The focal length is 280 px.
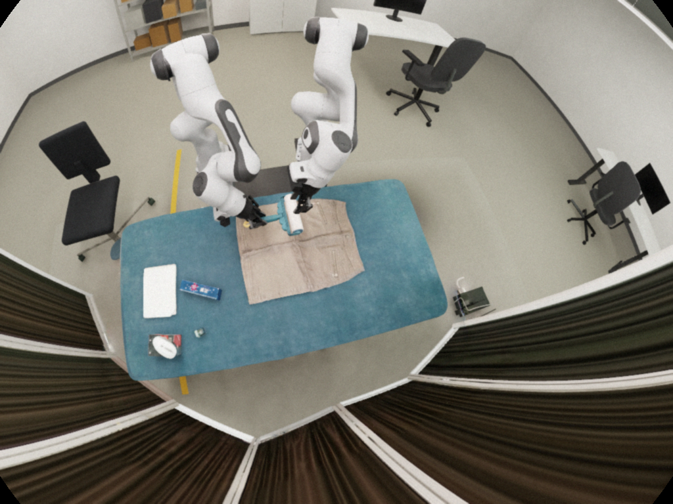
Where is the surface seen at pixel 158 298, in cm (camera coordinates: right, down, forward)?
(-72.7, 19.1, 96.5)

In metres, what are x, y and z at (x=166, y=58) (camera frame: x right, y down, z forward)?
(-0.476, -0.542, 0.546)

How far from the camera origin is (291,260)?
112.7 cm

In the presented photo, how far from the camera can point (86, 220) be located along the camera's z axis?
1.22 metres

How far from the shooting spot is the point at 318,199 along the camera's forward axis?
4.125ft

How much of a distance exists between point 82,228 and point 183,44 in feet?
4.43

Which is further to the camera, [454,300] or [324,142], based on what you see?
[454,300]

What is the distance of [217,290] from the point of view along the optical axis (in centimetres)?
99.7

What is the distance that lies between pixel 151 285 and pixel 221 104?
787 millimetres

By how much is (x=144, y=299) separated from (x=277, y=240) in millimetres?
630

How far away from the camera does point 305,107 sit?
0.98 meters

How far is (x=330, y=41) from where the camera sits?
2.122ft

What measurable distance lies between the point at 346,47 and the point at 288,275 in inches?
33.47

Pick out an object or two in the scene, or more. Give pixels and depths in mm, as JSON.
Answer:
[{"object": "lint roller", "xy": [293, 220], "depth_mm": 1022}, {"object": "white rectangular slab", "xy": [162, 299], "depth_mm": 967}, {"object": "office chair", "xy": [85, 208], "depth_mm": 1243}, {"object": "long blue box", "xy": [211, 293], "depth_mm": 989}]

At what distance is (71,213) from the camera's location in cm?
120.9

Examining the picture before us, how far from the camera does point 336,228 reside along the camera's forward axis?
3.995 feet

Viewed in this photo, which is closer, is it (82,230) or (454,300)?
(82,230)

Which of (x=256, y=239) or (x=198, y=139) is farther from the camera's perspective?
(x=256, y=239)
